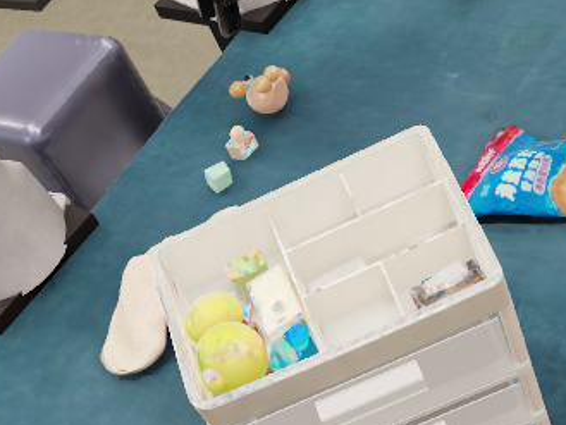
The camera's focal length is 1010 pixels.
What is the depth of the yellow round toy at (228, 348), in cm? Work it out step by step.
True size ≈ 6.5 cm
Edges: (210, 292), (241, 386)
Size in the image = √((241 - 210)² + (386 - 292)²) = 99 px
Depth = focal length · true size / size in the image = 1010 · 6.5 / 99 = 66.3 cm
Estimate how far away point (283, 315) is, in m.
0.653
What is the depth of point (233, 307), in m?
0.635
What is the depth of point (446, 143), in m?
1.025
